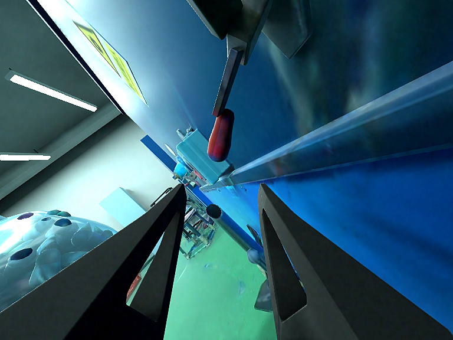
Operator: If you want to line up with the point at (124, 62), is it a left or a right move?
Robot: left
Operator: Please estimate the fingertips' distance from the clamp lever at (220, 150).
Robot: around 2.6 cm
Operator: Determine whether the light blue switch box at (208, 172) is positioned to the right of the gripper in the frame.
Robot: no
Operator: The gripper must shift which way to line up with the point at (386, 7), left or right?
Robot: right
Operator: How far the fingers are from the point at (350, 14)?
Robot: around 9.9 cm
Operator: Estimate how much forward motion is left before the fingertips draw level with the light blue switch box at (208, 172).
Robot: around 14.7 cm
Operator: Determine the axial distance between the fingertips and the point at (124, 62).
Robot: around 29.6 cm
